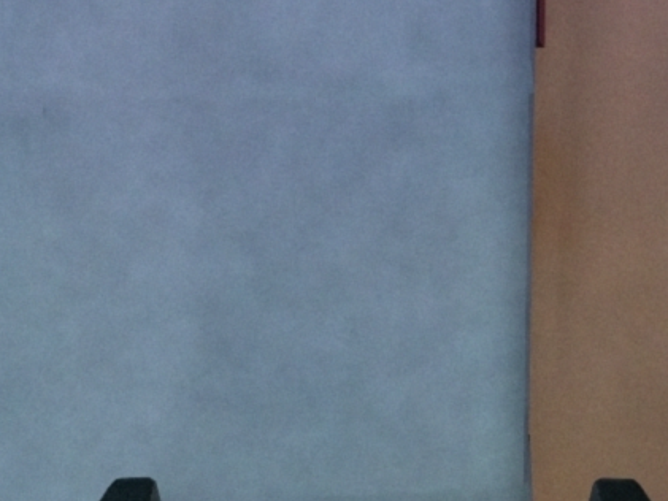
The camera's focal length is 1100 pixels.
Camera-to-spot at pixel 105,62 range? 162 mm
Depth check: which is nearer the camera, the spot at pixel 253,108 or the spot at pixel 543,340? the spot at pixel 253,108
Distance of the spot at pixel 483,257 from the lens? 176 mm
